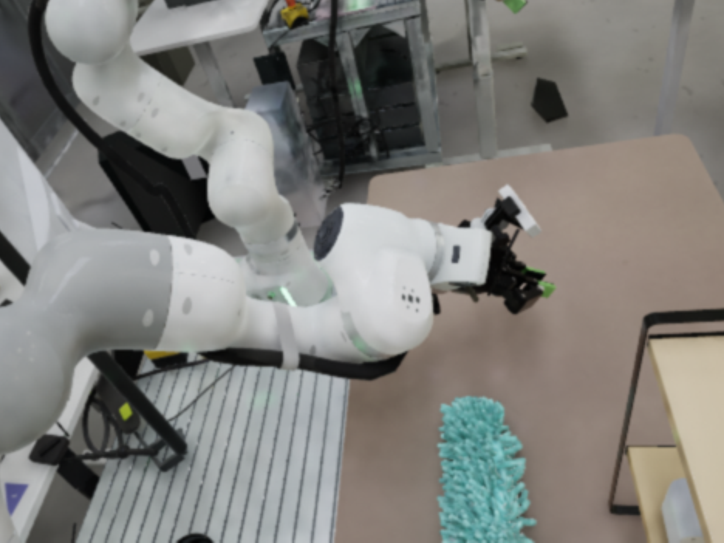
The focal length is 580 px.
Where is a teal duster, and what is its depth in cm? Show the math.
Location: (484, 517)
Opposite edges: (442, 469), (524, 469)
Apparent size = 524 - 442 = 82 px
True size ~ 9.5 cm
Depth = focal length * true size / apparent size = 580 * 9.5 / 82 = 67.2 cm
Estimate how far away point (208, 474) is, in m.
1.012
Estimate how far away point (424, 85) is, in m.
2.207
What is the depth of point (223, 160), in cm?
94.8
